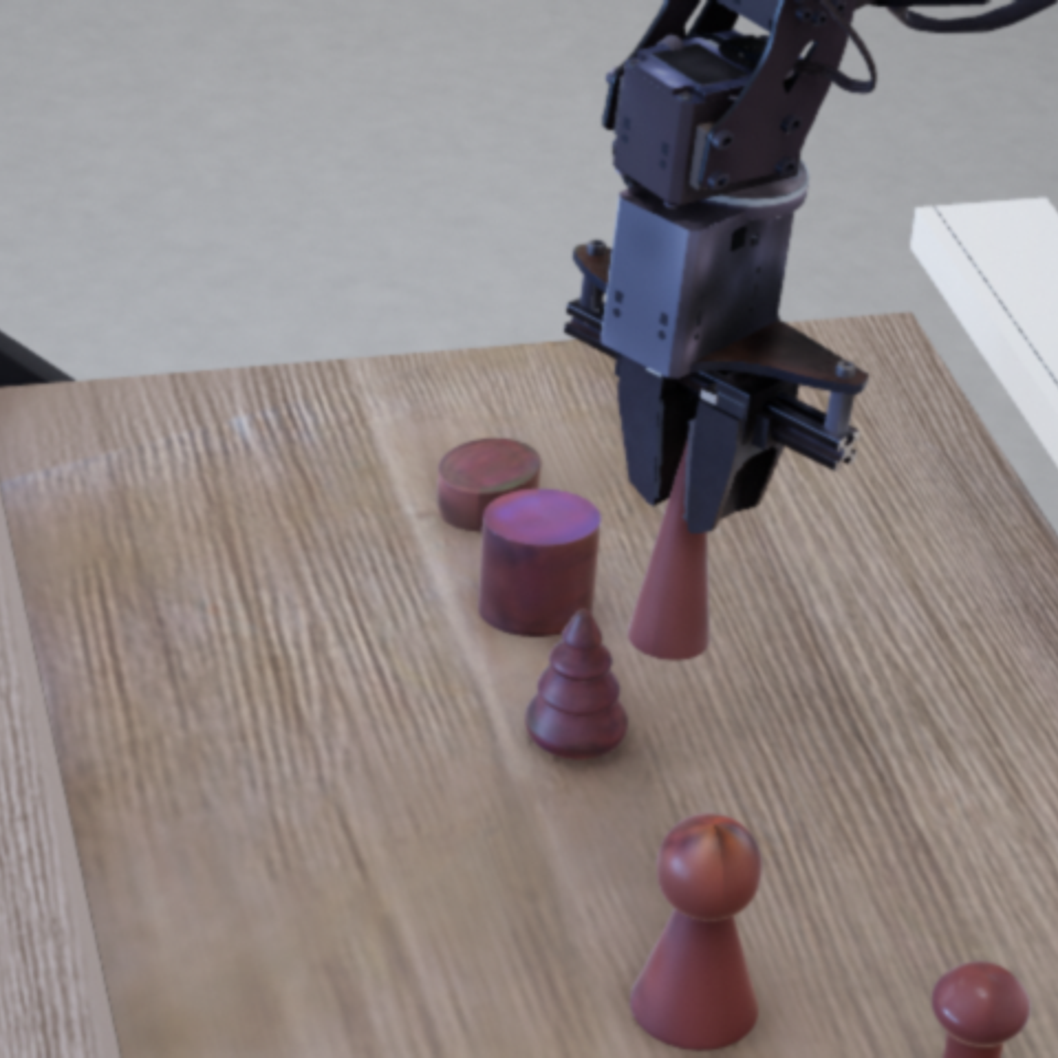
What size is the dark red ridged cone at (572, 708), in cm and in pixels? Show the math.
Actual size ≈ 4.0 cm
Opposite edges: (555, 644), (586, 757)
Size in pixels = √((586 − 555)² + (757 − 644)²) = 117 px
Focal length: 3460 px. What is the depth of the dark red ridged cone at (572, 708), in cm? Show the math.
Distance from the camera = focal length × actual size / size in pixels = 3460 × 4.0 / 117 = 118.3 cm
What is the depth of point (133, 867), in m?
1.11
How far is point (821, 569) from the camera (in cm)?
126.0
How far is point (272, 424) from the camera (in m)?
1.33
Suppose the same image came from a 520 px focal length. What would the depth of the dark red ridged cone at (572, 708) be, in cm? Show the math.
Distance from the camera = focal length × actual size / size in pixels = 520 × 4.0 / 117 = 17.8 cm
